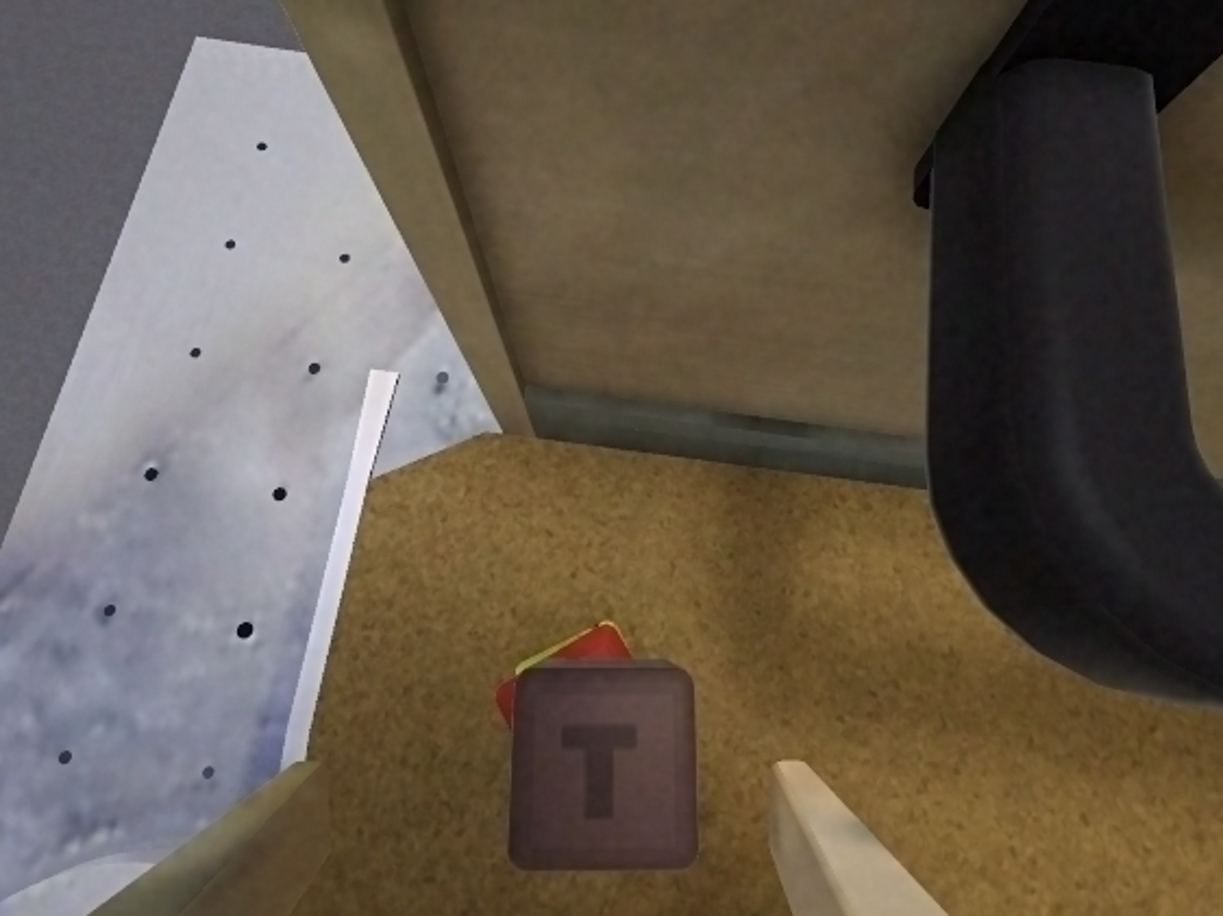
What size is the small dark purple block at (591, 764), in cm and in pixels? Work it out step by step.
Real size ≈ 3.3 cm
Opposite edges: (511, 764), (696, 764)
Size in the image = 696 − 511 = 185 px
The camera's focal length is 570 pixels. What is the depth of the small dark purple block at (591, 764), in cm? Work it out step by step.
Distance = focal length × real size / size in the image = 570 × 3.3 / 185 = 10.2 cm
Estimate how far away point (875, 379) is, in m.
0.18
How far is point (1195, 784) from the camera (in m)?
0.20
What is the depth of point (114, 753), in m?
0.38
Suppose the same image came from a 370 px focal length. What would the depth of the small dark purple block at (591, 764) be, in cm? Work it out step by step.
Distance = focal length × real size / size in the image = 370 × 3.3 / 185 = 6.6 cm
